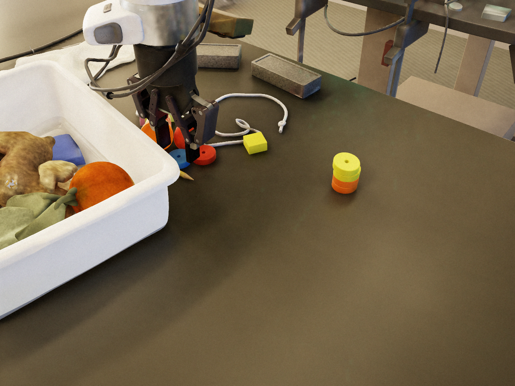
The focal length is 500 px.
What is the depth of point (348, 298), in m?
0.540
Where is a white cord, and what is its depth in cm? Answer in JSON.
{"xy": [281, 124], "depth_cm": 77.9}
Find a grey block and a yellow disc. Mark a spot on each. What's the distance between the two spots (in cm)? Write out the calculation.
Grey block: at (262, 68), depth ≈ 88.2 cm
Yellow disc: at (346, 168), depth ≈ 64.0 cm
Offset in the image plane ≈ 21.6 cm
Depth offset = 88.2 - 64.0 = 24.2 cm
Total distance = √(offset in the image plane² + depth offset²) = √(21.6² + 24.2²) = 32.4 cm
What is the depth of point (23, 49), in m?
1.006
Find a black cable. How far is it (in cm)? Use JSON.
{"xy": [36, 50], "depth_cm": 98.7}
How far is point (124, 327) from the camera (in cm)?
51.5
